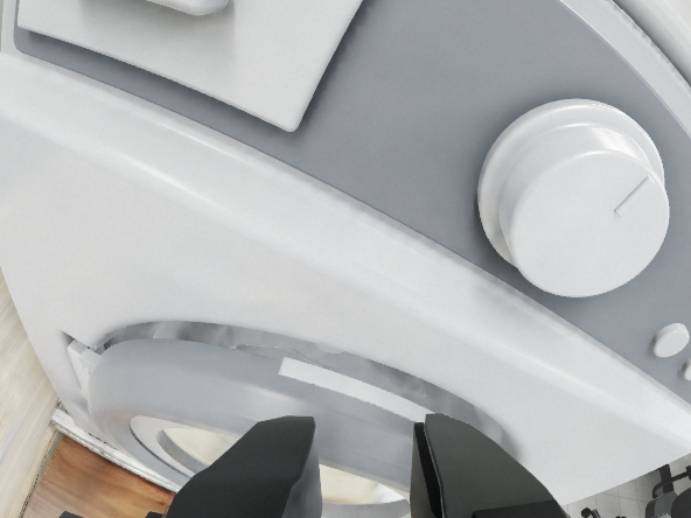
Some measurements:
Prompt: Tell me the up/down offset of the point at 126,153 relative to the end effector's line of sight in the wrist image. No need to be exact.
Response: up: 0.07 metres

Prompt: Gripper-to-point at 435,70 alignment offset, please. No need to be exact.
Response: right: 0.01 metres, then up: 0.08 metres

Prompt: To get my fingers lined up with the point at 126,153, which way and how far do I move sideways? No need to be exact.
Response: left: 0.06 metres

